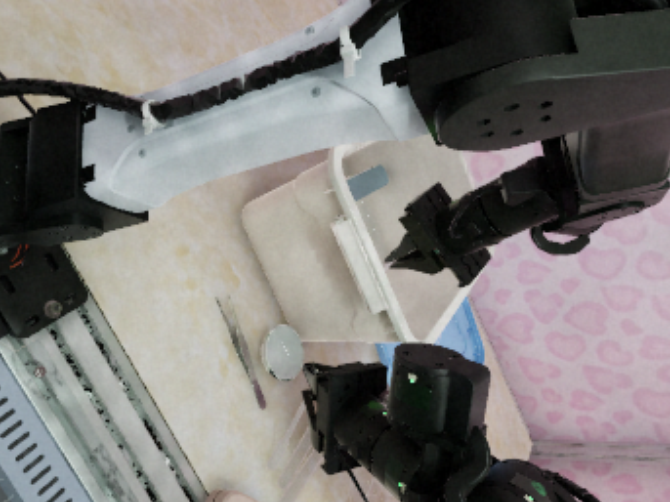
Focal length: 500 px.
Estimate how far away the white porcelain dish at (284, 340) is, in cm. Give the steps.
Real size ≈ 6.4 cm
Opposite edges: (282, 324), (282, 380)
Apparent size = 380 − 324 = 56 px
Depth = focal length × real size ÷ apparent size = 500 × 6.4 ÷ 56 = 57.1 cm
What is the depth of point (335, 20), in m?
0.23
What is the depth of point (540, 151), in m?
0.89
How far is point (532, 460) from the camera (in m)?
1.12
